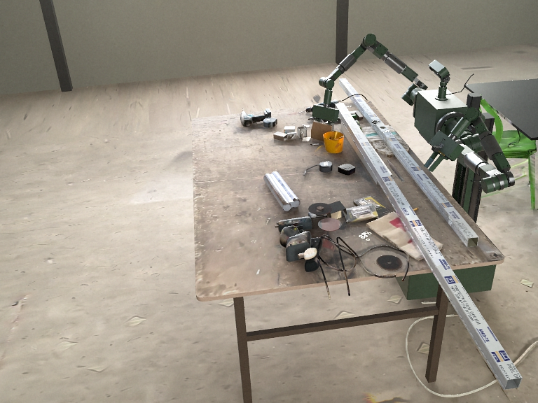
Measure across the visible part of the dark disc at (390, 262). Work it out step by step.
Actual size ≈ 10.1 cm
Opposite edges: (376, 262), (401, 262)
Apparent size = 401 - 376 = 25 px
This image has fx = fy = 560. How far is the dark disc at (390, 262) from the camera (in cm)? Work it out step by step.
Depth = focal length * actual size / apparent size = 560 * 10.1 / 25 = 226.2 cm
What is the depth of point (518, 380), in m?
1.700
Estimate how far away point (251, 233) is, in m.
2.442
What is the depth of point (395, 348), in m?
2.953
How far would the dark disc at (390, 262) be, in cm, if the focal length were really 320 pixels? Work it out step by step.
Depth = focal length * actual size / apparent size = 320 * 10.1 / 25 = 129.3 cm
